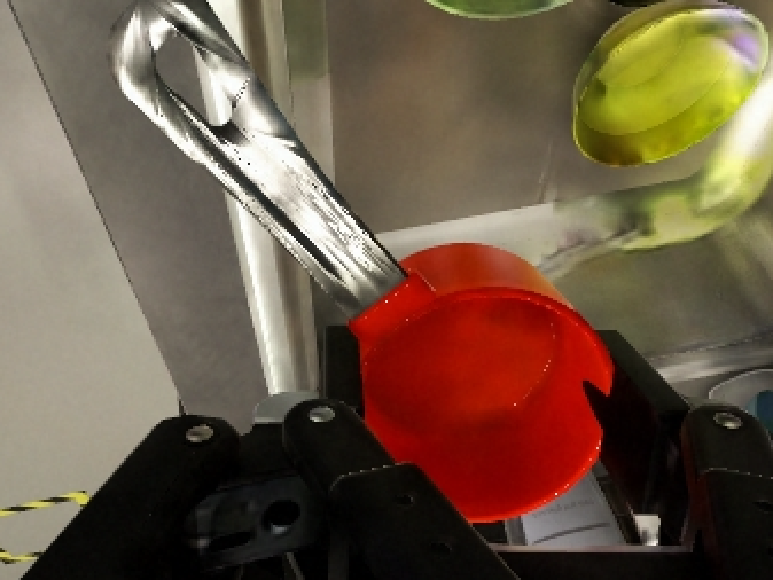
On which side, left or right, of the fingers is the yellow dish at <680, 65>?
Answer: Right
Does pointing the jaws straight at the yellow dish at <680, 65> require an upward or a downward shift in the gripper camera image?
Answer: Up
How far ahead of your fingertips is the yellow dish at <680, 65>, counting only the way the gripper faces?
Answer: About 36.5 cm
